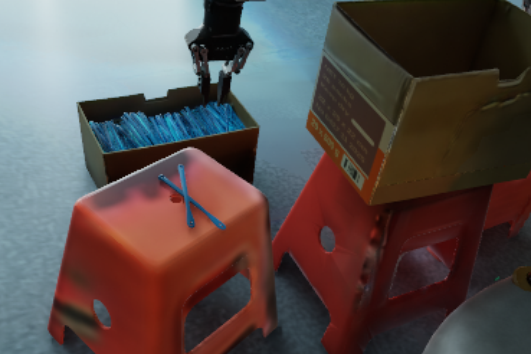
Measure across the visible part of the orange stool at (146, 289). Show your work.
Real size ≈ 36.1 cm
Edges: (84, 342), (261, 192)
Size in pixels = √((261 − 84)² + (342 − 192)²) = 232 px
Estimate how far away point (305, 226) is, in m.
1.03
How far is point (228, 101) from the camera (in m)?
1.34
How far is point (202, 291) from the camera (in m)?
0.79
